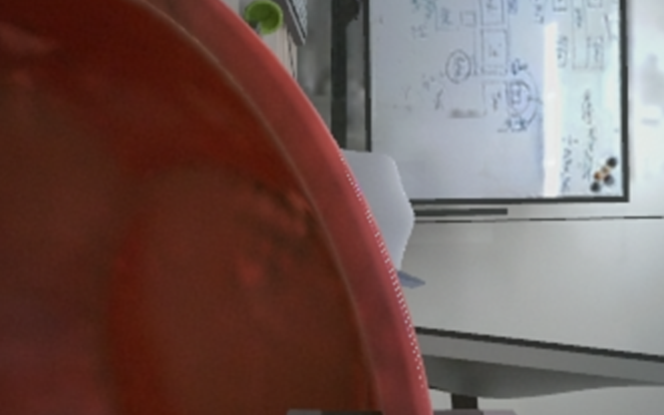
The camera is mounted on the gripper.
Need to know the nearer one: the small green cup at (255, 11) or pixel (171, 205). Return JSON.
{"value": "pixel (171, 205)"}
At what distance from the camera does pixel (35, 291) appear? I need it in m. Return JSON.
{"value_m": 0.190}
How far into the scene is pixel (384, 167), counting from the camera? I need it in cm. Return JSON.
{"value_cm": 195.4}
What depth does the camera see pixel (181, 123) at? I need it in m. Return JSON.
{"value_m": 0.155}
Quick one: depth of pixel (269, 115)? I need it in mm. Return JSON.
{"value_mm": 91}
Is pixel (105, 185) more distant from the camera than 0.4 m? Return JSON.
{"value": false}
